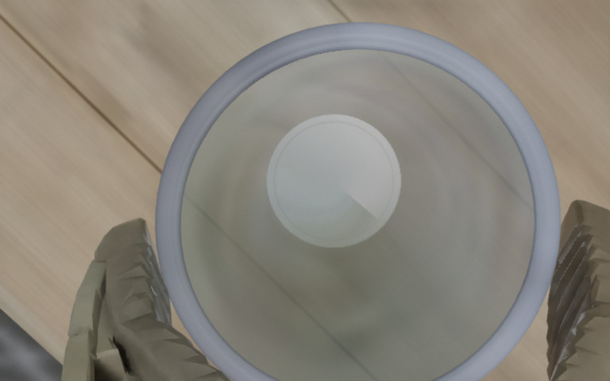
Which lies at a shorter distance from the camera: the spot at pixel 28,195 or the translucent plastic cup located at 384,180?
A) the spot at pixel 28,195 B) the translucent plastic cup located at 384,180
B) the translucent plastic cup located at 384,180
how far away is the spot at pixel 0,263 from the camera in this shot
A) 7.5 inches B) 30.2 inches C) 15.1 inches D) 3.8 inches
C) 15.1 inches
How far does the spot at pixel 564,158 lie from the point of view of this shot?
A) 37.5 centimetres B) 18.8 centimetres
A) 37.5 centimetres
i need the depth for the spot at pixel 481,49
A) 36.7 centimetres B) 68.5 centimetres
A) 36.7 centimetres
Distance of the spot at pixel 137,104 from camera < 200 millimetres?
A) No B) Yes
A) No
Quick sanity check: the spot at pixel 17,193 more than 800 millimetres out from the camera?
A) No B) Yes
A) No
